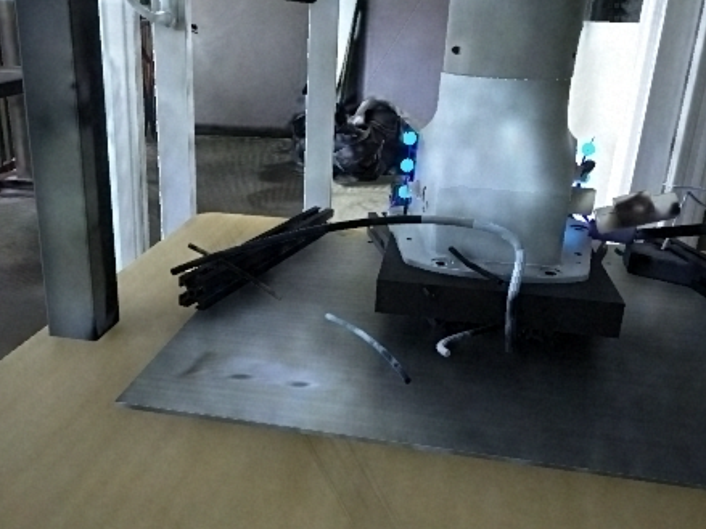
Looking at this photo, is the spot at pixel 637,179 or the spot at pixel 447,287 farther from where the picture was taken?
the spot at pixel 637,179

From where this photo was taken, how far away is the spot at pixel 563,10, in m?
0.553m

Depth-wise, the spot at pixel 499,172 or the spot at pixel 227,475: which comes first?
the spot at pixel 227,475

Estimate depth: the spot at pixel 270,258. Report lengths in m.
0.660m

